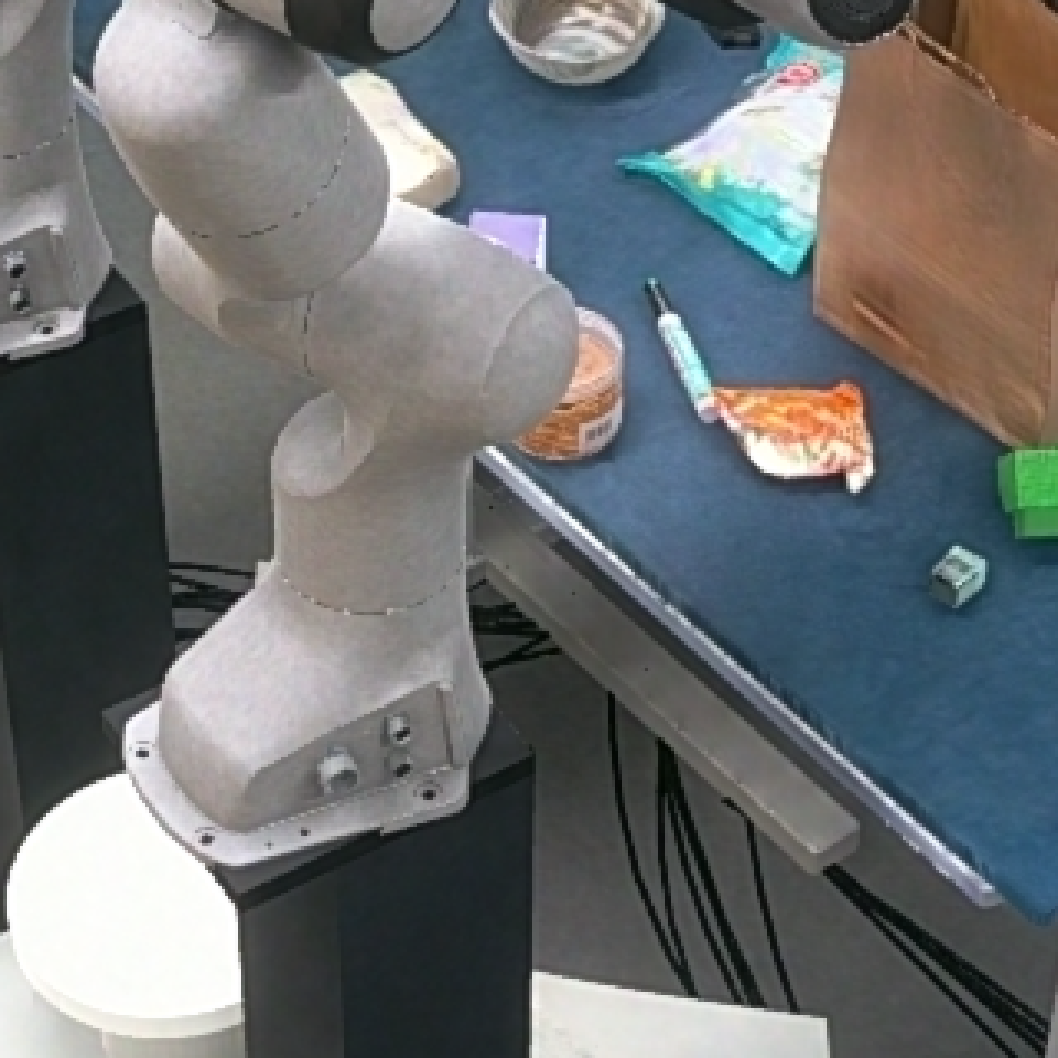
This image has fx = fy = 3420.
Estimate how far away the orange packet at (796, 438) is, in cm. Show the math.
Real span ≈ 8.7 cm
Opposite edges: (737, 440), (869, 437)
Span in the image = sqrt((869 - 737)^2 + (440 - 437)^2) = 132 px
Distance = focal length * real span / span in the image = 3420 * 8.7 / 132 = 225.4 cm
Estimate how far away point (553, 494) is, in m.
2.261
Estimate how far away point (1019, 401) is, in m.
2.263
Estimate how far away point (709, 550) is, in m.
2.210
